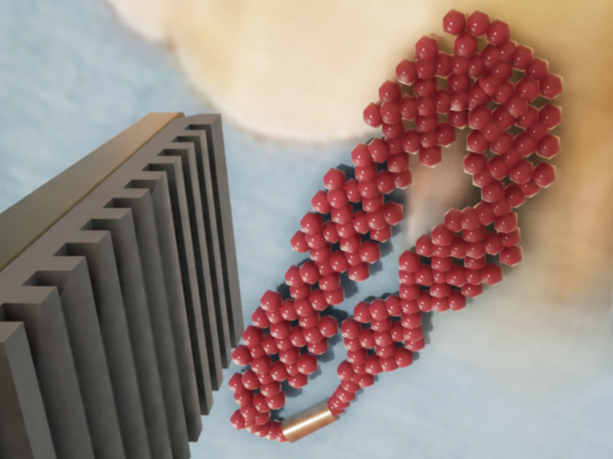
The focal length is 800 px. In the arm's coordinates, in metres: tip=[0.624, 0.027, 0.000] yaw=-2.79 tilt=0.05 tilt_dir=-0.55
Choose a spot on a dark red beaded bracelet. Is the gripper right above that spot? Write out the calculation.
Dark red beaded bracelet: at (463, 98)
Going straight down, the gripper lands at: (429, 150)
Offset right in the picture ≈ 0.004 m
Offset up in the picture ≈ 0.007 m
Picture right, in the arm's axes = (cos(yaw), sin(yaw)) = (cos(-2.79), sin(-2.79)) = (-0.939, -0.344)
Picture up, in the arm's axes = (-sin(yaw), cos(yaw)) = (0.344, -0.939)
Move = offset right * picture right + offset up * picture up = 0.004 * (-0.939, -0.344) + 0.007 * (0.344, -0.939) = (-0.001, -0.008) m
Goal = tip + move = (0.624, 0.027) + (-0.001, -0.008) = (0.623, 0.019) m
Length of the move = sqrt((-0.001)^2 + (-0.008)^2) = 0.008 m
Lined up (within 0.02 m)? 0.008 < 0.02, so yes
